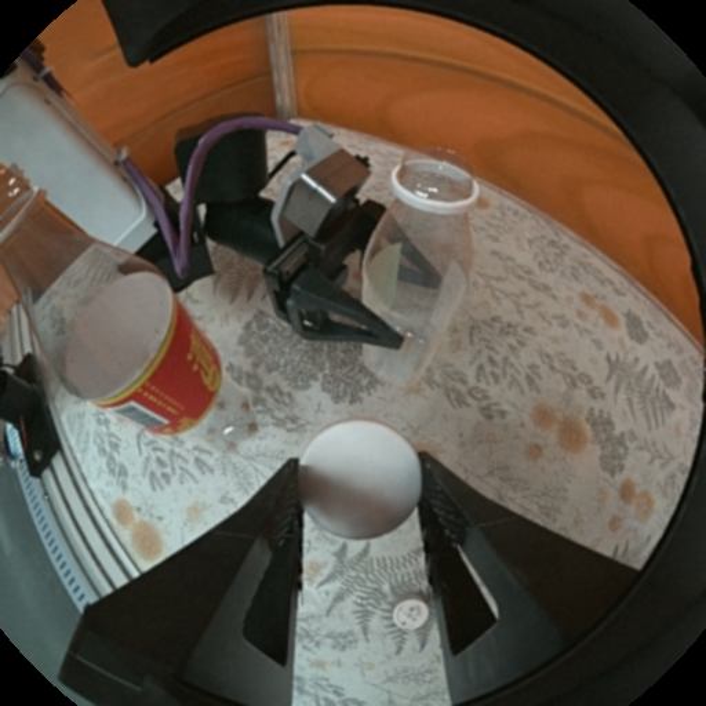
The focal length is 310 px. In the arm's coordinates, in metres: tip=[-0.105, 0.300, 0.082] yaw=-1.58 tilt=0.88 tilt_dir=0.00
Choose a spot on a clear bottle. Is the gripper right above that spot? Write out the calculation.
Clear bottle: pixel (97, 338)
Where the gripper would land: (357, 488)
Offset right in the picture ≈ -0.092 m
Offset up in the picture ≈ 0.037 m
Picture right, in the arm's axes = (cos(yaw), sin(yaw)) = (cos(-1.58), sin(-1.58)) = (-0.009, -1.000)
Picture up, in the arm's axes = (-sin(yaw), cos(yaw)) = (1.000, -0.009)
Move = offset right × picture right + offset up × picture up = -0.092 × (-0.009, -1.000) + 0.037 × (1.000, -0.009) = (0.038, 0.092) m
Target = tip + move = (-0.105, 0.300) + (0.038, 0.092) = (-0.067, 0.392) m
Length of the move = √(0.038² + 0.092²) = 0.100 m
Lined up (within 0.02 m)? 0.100 ≥ 0.02, so no
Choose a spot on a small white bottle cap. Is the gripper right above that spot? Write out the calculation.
Small white bottle cap: pixel (407, 615)
Where the gripper would land: (357, 488)
Offset right in the picture ≈ 0.034 m
Offset up in the picture ≈ -0.112 m
Picture right, in the arm's axes = (cos(yaw), sin(yaw)) = (cos(-1.58), sin(-1.58)) = (-0.009, -1.000)
Picture up, in the arm's axes = (-sin(yaw), cos(yaw)) = (1.000, -0.009)
Move = offset right × picture right + offset up × picture up = 0.034 × (-0.009, -1.000) + (-0.112) × (1.000, -0.009) = (-0.112, -0.033) m
Target = tip + move = (-0.105, 0.300) + (-0.112, -0.033) = (-0.217, 0.267) m
Length of the move = √((-0.112)² + (-0.033)²) = 0.117 m
Lined up (within 0.02 m)? 0.117 ≥ 0.02, so no
